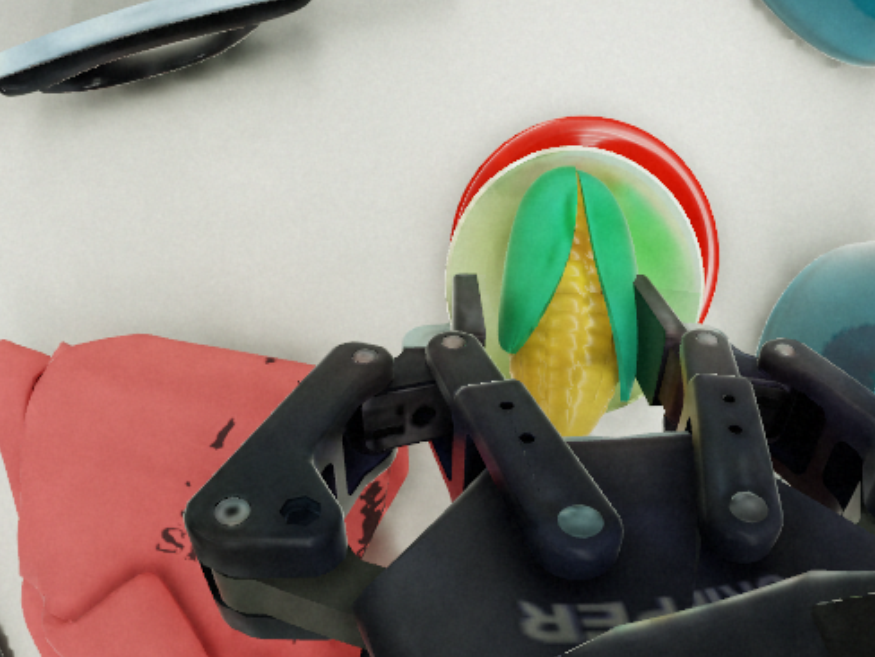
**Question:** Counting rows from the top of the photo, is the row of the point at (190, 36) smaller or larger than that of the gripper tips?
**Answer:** smaller

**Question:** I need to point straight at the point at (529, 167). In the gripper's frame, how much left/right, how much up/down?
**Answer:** 0.5cm left, then 3.5cm up

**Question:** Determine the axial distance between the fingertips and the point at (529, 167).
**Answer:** 2.1cm

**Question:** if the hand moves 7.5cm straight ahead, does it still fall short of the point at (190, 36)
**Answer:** no

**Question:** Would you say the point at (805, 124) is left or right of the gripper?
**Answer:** right

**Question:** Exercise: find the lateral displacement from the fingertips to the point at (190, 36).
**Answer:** 12.0cm left

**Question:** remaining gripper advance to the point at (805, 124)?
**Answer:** 6.5cm

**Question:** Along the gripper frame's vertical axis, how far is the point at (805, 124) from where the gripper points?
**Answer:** 5.1cm up

